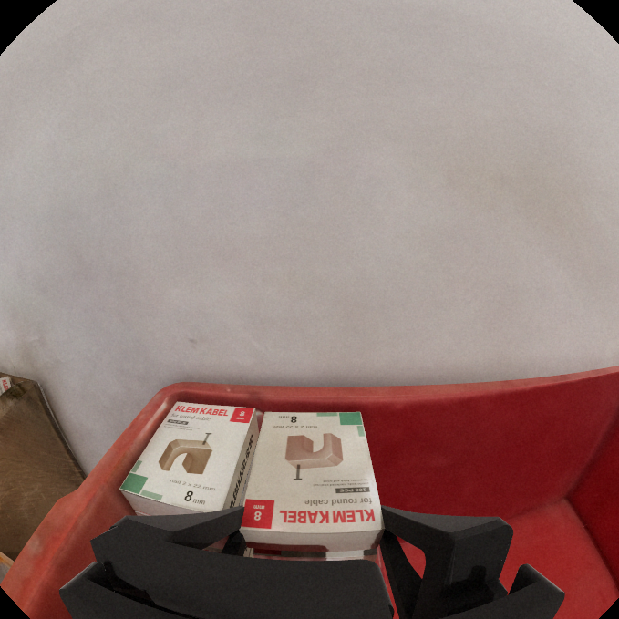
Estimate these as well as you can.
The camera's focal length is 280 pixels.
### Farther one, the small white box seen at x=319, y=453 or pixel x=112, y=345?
pixel x=112, y=345

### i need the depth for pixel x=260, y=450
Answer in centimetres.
14.6 cm

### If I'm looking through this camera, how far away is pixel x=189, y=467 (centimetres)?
13.6 cm

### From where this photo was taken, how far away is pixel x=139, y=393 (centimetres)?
22.4 cm

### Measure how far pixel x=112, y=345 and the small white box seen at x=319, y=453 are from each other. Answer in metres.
0.201 m

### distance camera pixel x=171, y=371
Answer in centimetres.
21.6 cm

